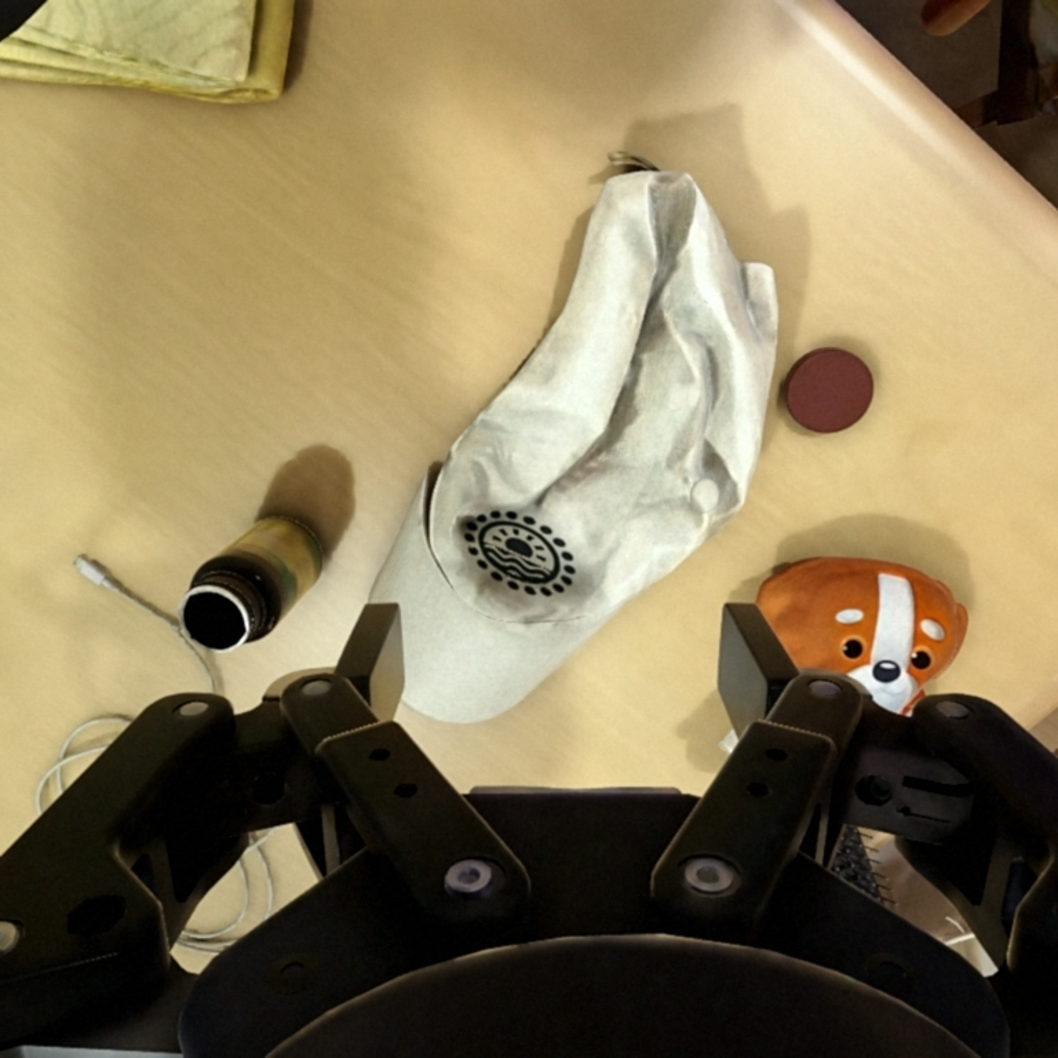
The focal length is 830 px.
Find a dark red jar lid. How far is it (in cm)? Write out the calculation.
Position in the image: (843, 380)
Opposite edges: (798, 359), (858, 420)
Apparent size = sqrt((858 - 798)^2 + (420 - 359)^2) = 86 px
Actual size ≈ 4.1 cm
Distance = focal length * actual size / apparent size = 830 * 4.1 / 86 = 39.6 cm
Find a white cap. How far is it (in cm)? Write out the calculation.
Position in the image: (637, 434)
Opposite edges: (450, 721), (727, 238)
Apparent size = sqrt((727 - 450)^2 + (721 - 238)^2) = 557 px
Actual size ≈ 27.1 cm
Distance = focal length * actual size / apparent size = 830 * 27.1 / 557 = 40.4 cm
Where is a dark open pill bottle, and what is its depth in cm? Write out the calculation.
Position in the image: (252, 590)
Opposite edges: (217, 552), (282, 618)
Apparent size = sqrt((282 - 217)^2 + (618 - 552)^2) = 93 px
Actual size ≈ 4.6 cm
Distance = focal length * actual size / apparent size = 830 * 4.6 / 93 = 41.1 cm
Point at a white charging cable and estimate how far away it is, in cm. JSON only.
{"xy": [102, 579], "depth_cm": 48.5}
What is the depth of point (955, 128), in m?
0.37
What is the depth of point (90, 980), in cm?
8.5
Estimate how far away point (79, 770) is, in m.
0.54
